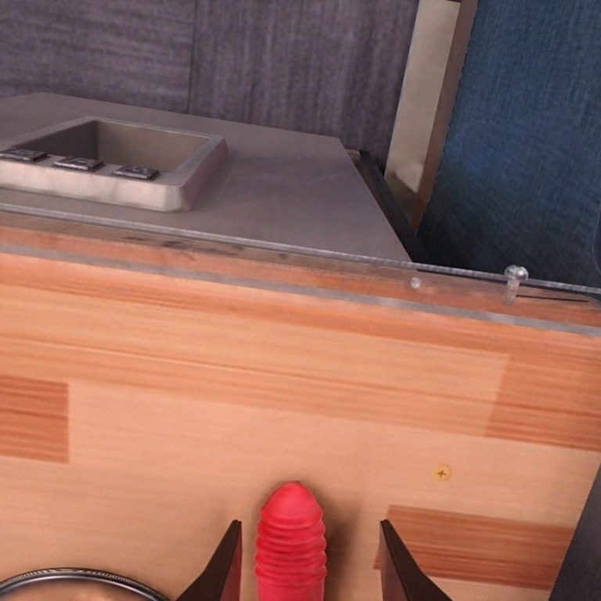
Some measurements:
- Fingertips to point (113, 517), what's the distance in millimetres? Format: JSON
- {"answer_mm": 71}
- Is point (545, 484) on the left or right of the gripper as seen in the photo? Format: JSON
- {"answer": "right"}
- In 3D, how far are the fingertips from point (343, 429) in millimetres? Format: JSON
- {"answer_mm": 34}
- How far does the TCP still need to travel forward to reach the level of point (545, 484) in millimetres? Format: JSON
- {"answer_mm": 17}
